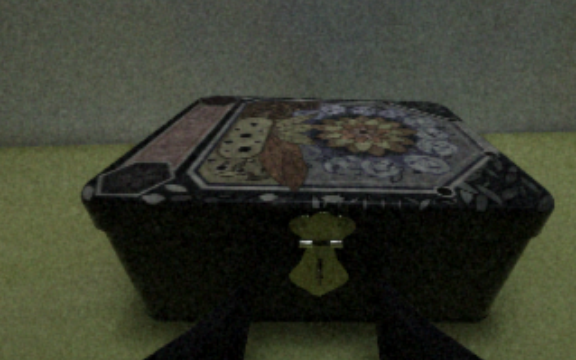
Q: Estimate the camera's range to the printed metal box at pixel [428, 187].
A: 9.5 cm
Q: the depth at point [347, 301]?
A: 11.8 cm
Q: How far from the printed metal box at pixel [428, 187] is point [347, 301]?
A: 6.1 cm
